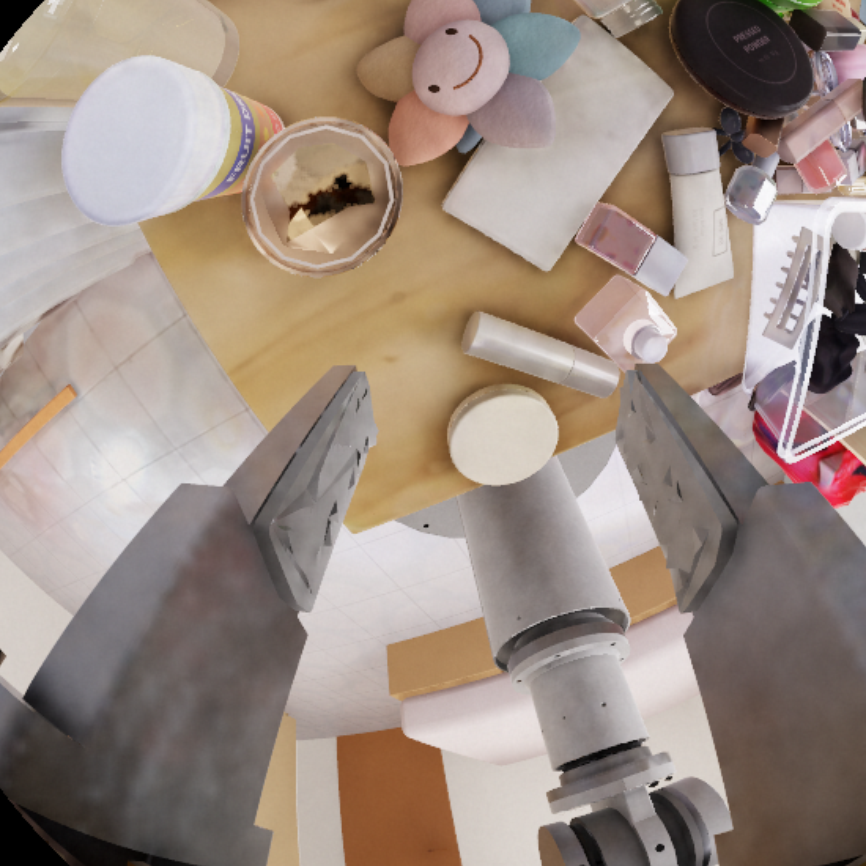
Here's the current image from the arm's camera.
**In this picture, how far from the camera is the dark round compact at <766, 73>, in centimeters?**
13.7 cm

**The dark round compact at <766, 73> — how much sideways and how much up or down to line up, in centimeters?**
14.7 cm right, then 12.8 cm up

**Which is closer, point <674, 200> or point <140, 192>, to the gripper fingertips?**
point <140, 192>

